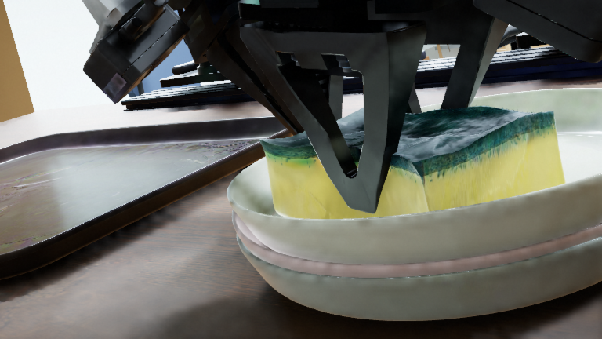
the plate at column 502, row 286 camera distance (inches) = 8.7
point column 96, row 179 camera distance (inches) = 22.9
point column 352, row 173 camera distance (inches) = 10.6
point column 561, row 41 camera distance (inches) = 7.7
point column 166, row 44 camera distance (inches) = 13.1
